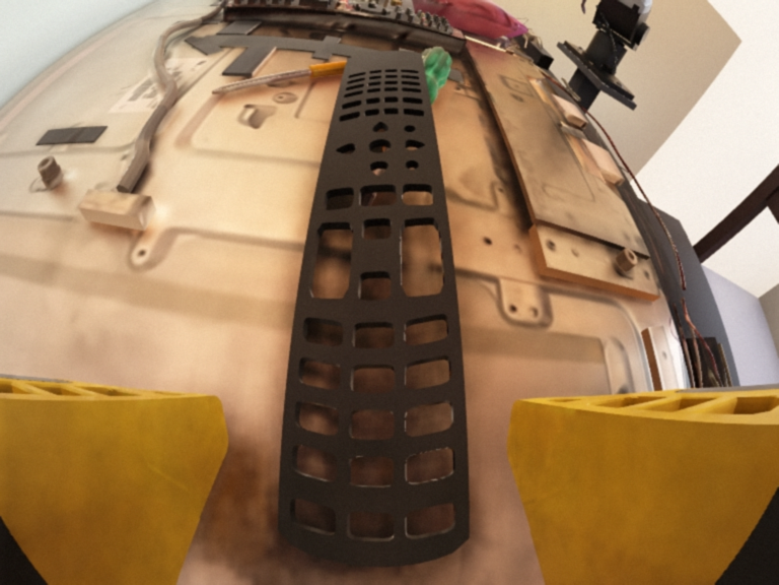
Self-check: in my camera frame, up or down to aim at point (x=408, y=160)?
up

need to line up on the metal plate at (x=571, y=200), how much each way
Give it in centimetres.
11.0 to the right, then 6.7 up

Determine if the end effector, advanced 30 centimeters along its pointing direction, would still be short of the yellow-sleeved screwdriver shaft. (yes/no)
No

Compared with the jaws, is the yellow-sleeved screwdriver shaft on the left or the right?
left

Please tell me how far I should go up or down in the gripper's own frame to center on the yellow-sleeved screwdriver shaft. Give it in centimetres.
15.9 up

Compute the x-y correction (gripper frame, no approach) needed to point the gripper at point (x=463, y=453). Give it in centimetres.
2.5 to the right, then 1.2 down

